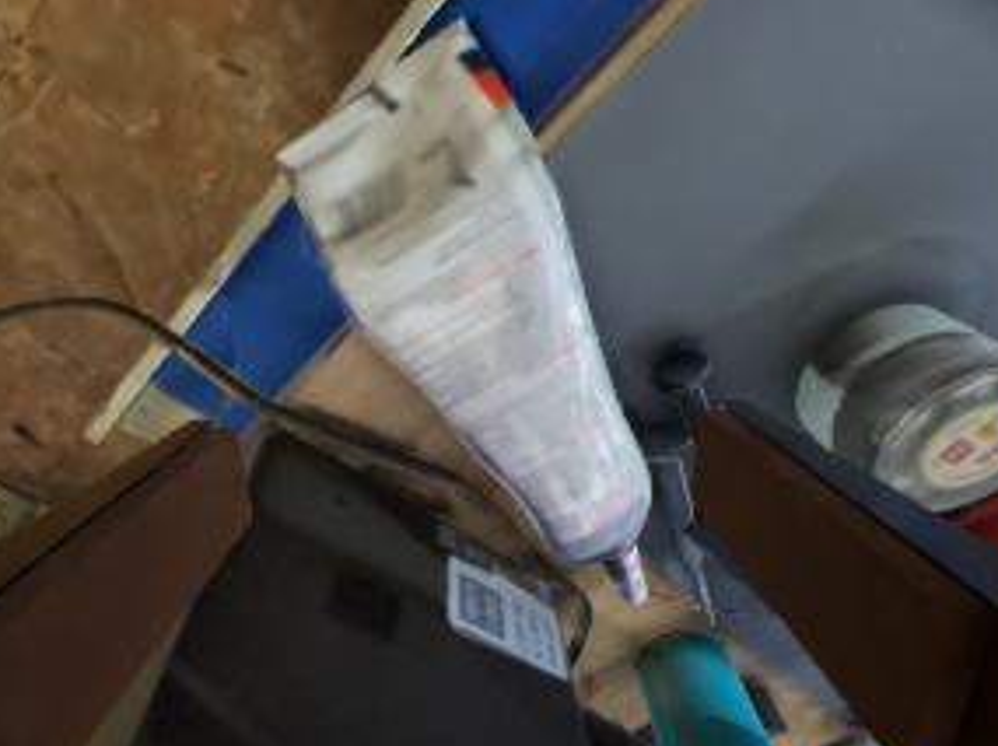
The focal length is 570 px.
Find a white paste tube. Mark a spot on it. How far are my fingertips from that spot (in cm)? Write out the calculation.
Where the fingertips would meet: at (470, 464), depth ~ 8.4 cm
White paste tube: at (544, 415), depth ~ 15.7 cm
Ahead = object depth - fingertip depth = 15.7 - 8.4 = 7.3 cm
Right of the fingertips ~ 1.9 cm
Down from the fingertips ~ -1.1 cm
Straight-line distance = sqrt(ahead**2 + right**2 + down**2) = sqrt(7.3**2 + 1.9**2 + (-1.1)**2) = 7.6 cm
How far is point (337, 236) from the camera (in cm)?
15.8
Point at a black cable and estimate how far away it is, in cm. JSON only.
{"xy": [201, 358], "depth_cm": 18.0}
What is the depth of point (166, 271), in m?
0.85
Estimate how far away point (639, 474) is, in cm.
16.9
